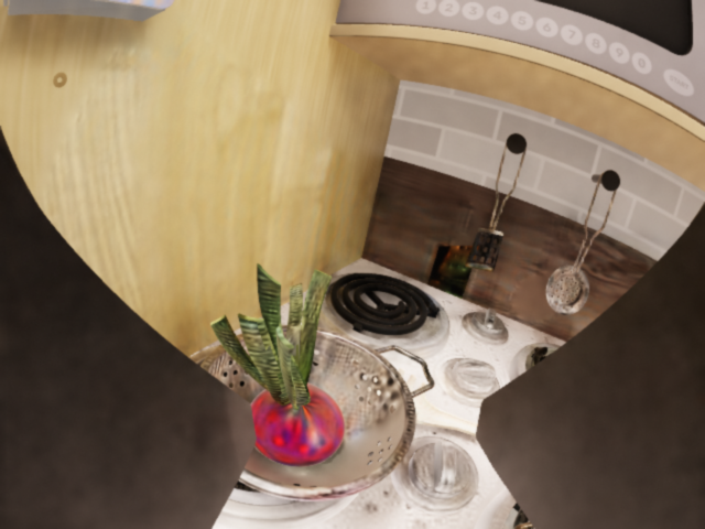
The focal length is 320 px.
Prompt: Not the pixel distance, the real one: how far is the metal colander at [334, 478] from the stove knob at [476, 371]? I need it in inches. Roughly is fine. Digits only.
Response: 6

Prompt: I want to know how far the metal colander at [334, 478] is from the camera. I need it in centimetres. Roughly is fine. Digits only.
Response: 11

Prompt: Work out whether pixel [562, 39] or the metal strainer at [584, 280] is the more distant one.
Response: metal strainer at [584, 280]

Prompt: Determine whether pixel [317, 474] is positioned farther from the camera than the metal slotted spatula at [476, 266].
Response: nope

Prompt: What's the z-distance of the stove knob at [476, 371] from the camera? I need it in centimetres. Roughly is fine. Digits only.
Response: 22

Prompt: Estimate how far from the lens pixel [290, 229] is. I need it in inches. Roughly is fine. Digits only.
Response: 10

